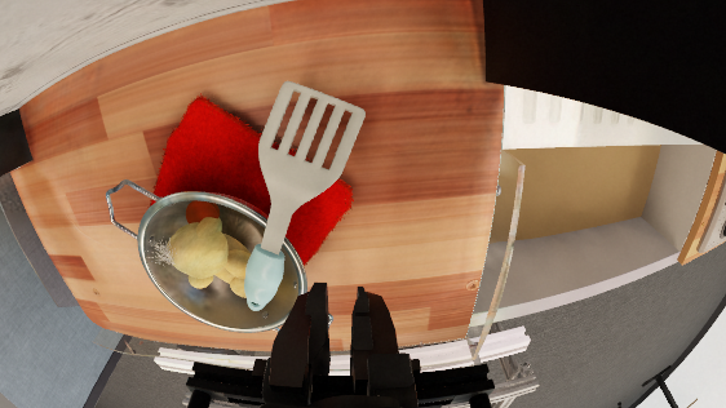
Input: how much do we shift the wrist sideways to center the fingers on point (423, 230)
1: left 0.046 m
2: right 0.046 m
Output: 2: right 0.046 m
Input: how much do we shift the wrist sideways to center the fingers on the spatula
Output: left 0.017 m
Input: how much do we shift the wrist sideways to center the fingers on point (224, 249)
1: right 0.057 m
2: left 0.057 m
Output: 2: left 0.057 m
Input: how much do we shift the wrist sideways to center the fingers on point (235, 258)
1: left 0.055 m
2: right 0.055 m
Output: 1: left 0.055 m
Input: If the gripper moves 0.03 m in the direction it points, is it still short of the spatula, or not?
1: Yes
2: No
Output: 2: No
Input: What's the remaining forward stroke to point (235, 258)?
1: 0.098 m
2: 0.017 m
3: 0.055 m
4: 0.031 m
Output: 4: 0.031 m
Input: Advance the TCP 0.11 m along its approach direction: would it remain short of point (423, 230)?
1: Yes
2: No
Output: 2: No
Input: Please estimate how far point (224, 249) lies ahead of the gripper tips along its pointing axis.
1: 0.044 m
2: 0.025 m
3: 0.077 m
Output: 2: 0.025 m
